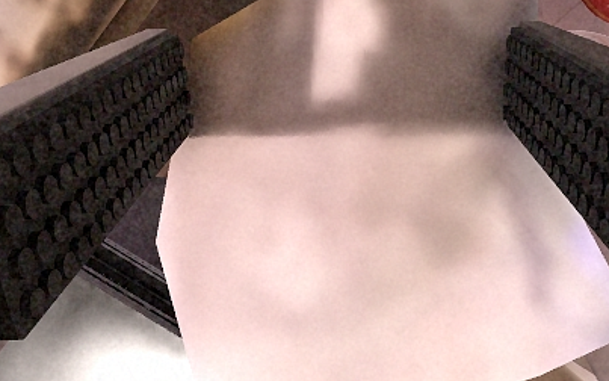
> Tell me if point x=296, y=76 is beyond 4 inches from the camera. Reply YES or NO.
YES
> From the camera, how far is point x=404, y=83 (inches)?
I'd say 4.9 inches.
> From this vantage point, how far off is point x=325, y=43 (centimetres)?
About 12.6 centimetres from the camera.
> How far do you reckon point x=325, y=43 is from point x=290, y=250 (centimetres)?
approx 4.4 centimetres
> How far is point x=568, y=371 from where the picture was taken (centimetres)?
I'd say 66.9 centimetres.
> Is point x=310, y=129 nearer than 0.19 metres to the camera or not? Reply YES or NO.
YES
